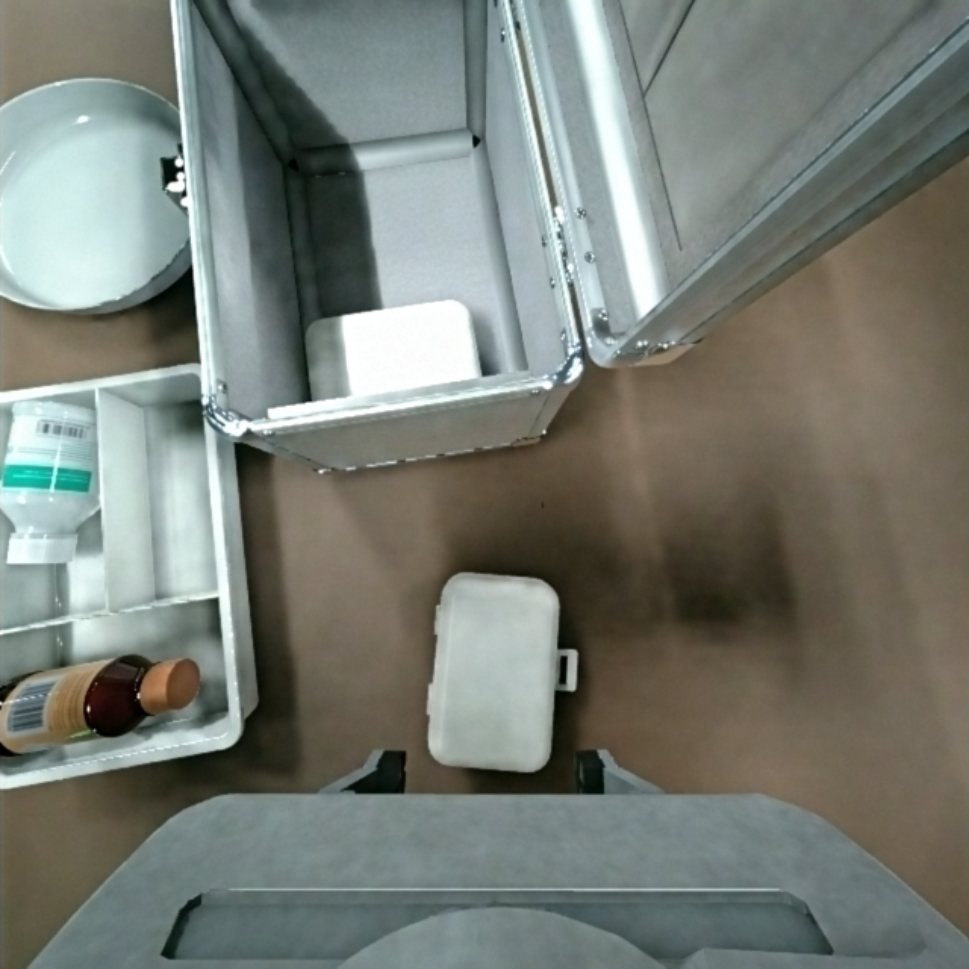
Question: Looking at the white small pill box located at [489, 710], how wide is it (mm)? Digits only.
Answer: 91

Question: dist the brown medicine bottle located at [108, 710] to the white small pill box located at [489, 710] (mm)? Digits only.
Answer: 213

